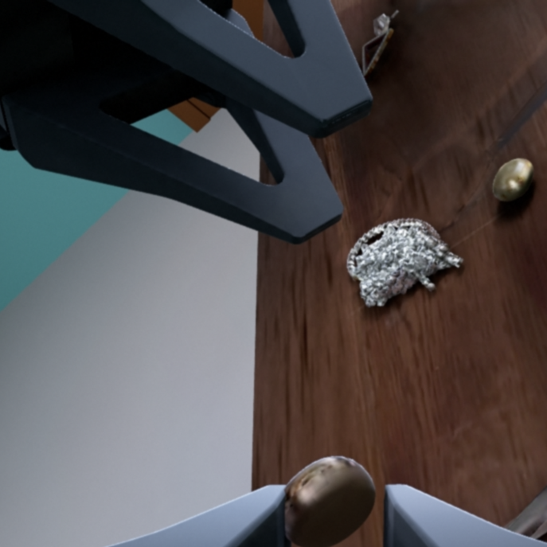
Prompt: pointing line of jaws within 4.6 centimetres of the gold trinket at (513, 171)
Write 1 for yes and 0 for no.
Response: 0

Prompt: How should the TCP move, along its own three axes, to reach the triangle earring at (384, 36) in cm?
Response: right by 1.9 centimetres, up by 8.5 centimetres, forward by 26.4 centimetres

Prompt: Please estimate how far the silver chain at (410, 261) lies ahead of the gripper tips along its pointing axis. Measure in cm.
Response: 15.9 centimetres

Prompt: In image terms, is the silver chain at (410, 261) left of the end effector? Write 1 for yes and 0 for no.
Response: 0

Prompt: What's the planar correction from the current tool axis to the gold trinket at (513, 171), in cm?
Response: right by 5.2 centimetres, up by 3.4 centimetres

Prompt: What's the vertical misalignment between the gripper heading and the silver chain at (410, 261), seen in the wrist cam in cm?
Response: up by 0.4 centimetres

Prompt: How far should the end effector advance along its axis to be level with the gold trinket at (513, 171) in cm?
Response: 15.0 centimetres

